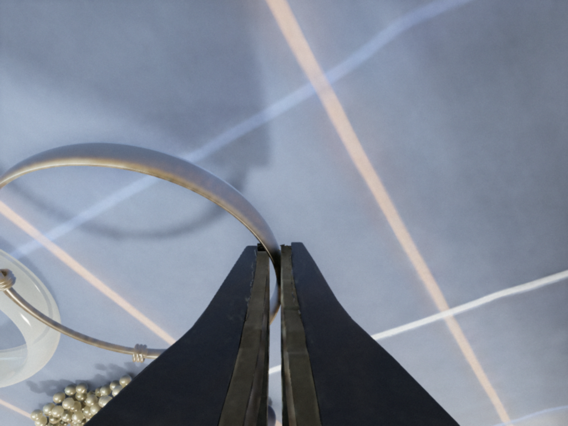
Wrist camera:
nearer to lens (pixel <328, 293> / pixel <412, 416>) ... pixel <412, 416>
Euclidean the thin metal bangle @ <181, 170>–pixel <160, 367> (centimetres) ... 3.8
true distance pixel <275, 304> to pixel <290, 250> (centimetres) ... 1.7
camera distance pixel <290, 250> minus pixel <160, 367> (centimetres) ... 3.8
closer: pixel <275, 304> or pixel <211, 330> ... pixel <211, 330>
